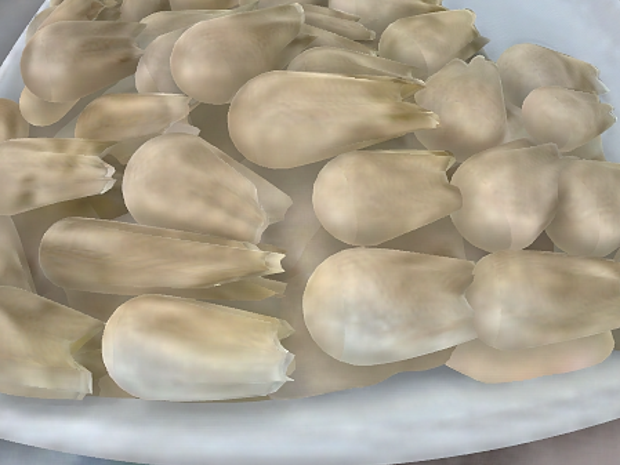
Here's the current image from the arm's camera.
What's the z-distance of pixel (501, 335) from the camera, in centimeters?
8.4 centimeters.
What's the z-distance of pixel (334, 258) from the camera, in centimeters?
8.8 centimeters.
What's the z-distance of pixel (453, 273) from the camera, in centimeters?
8.9 centimeters.
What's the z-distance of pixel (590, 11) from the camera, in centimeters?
17.8 centimeters.
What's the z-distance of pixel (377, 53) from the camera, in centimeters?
14.1 centimeters.
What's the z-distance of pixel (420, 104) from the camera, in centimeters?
11.9 centimeters.
